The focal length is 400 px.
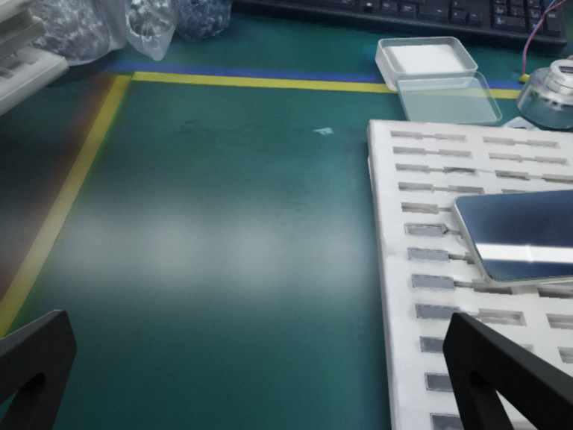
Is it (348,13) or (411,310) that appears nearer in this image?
(411,310)

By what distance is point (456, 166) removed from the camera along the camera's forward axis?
0.312 meters

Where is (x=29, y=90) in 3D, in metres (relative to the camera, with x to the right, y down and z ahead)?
(-0.182, -0.088, 0.286)

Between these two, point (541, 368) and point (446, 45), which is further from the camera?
point (446, 45)

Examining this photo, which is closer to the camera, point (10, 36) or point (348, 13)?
point (10, 36)

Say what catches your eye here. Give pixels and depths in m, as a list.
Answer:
- dark blue phone [518,229]: 0.265 m
- clear plastic box [463,94]: 0.389 m
- stacked tray [32,24]: 0.290 m
- small grey rectangular block [445,258]: 0.259 m
- silver stepped cylinder [536,101]: 0.373 m

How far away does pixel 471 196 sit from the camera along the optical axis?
0.926ft

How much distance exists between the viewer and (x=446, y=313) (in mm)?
236

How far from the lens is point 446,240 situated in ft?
0.878

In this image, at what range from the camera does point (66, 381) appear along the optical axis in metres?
0.102

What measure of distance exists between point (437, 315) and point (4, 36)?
1.114 feet

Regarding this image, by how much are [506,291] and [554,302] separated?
26mm

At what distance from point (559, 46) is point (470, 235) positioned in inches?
13.01

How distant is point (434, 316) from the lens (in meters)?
0.235

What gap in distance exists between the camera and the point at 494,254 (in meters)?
0.253

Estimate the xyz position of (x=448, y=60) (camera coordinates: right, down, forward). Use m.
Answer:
(0.166, -0.159, 0.416)

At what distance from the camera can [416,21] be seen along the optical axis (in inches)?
18.22

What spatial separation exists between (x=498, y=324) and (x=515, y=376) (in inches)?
6.79
